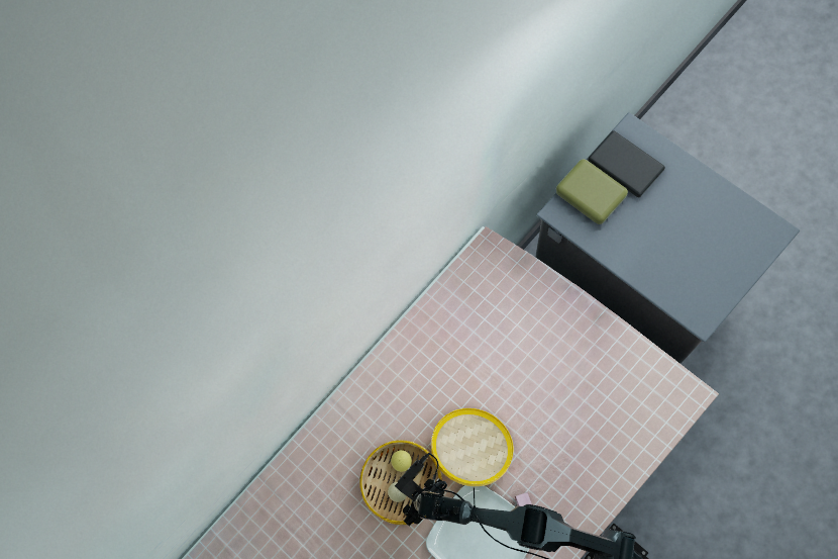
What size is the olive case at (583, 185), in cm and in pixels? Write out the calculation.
Real size ≈ 16.9 cm
Opposite edges: (567, 173), (615, 209)
Apparent size = √((615 - 567)² + (209 - 173)²) = 60 px
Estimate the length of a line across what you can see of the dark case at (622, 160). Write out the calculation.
Real size ≈ 19.1 cm
Opposite edges: (599, 143), (652, 182)
Apparent size = √((652 - 599)² + (182 - 143)²) = 66 px
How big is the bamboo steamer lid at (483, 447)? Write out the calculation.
Real size ≈ 22.5 cm
Opposite edges: (431, 447), (513, 447)
Apparent size = 513 - 431 = 82 px
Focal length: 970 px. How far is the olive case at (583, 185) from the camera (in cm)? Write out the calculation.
Depth = focal length · real size / apparent size = 970 · 16.9 / 60 = 273.2 cm
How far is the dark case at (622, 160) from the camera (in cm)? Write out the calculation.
Depth = focal length · real size / apparent size = 970 · 19.1 / 66 = 280.7 cm
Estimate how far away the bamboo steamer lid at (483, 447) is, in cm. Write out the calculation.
Depth = focal length · real size / apparent size = 970 · 22.5 / 82 = 266.2 cm
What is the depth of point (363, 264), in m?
2.26
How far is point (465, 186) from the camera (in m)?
2.49
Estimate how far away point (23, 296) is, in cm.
124.8
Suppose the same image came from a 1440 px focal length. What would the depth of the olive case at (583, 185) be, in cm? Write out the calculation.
Depth = focal length · real size / apparent size = 1440 · 16.9 / 60 = 405.6 cm
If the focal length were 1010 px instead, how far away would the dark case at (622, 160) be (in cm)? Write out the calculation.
Depth = focal length · real size / apparent size = 1010 · 19.1 / 66 = 292.3 cm
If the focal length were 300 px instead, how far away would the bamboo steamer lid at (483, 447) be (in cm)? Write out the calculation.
Depth = focal length · real size / apparent size = 300 · 22.5 / 82 = 82.3 cm
